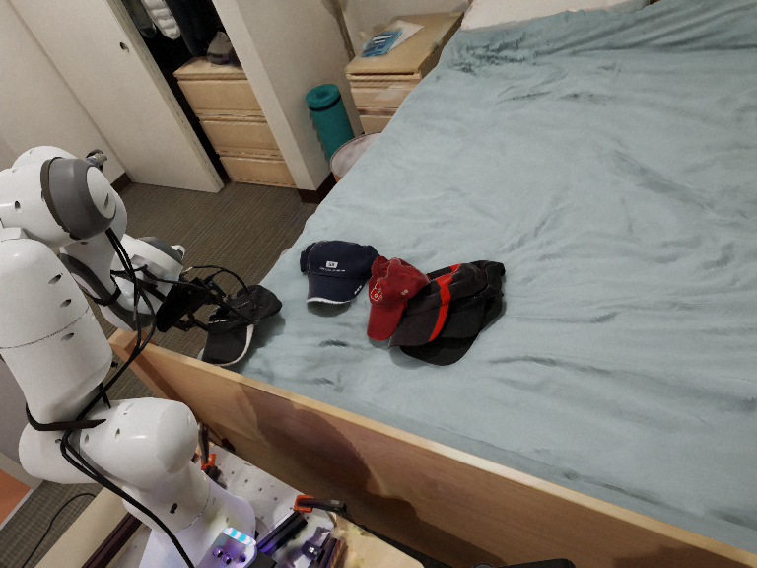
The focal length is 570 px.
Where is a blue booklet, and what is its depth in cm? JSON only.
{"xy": [374, 44], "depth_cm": 267.6}
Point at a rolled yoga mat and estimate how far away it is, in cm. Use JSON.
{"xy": [331, 105], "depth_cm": 277.0}
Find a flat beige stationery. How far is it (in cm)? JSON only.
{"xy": [406, 29], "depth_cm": 271.3}
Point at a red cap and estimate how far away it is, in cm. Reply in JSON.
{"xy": [384, 280], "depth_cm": 125.3}
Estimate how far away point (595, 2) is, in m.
1.92
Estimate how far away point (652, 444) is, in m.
0.98
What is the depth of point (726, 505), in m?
0.87
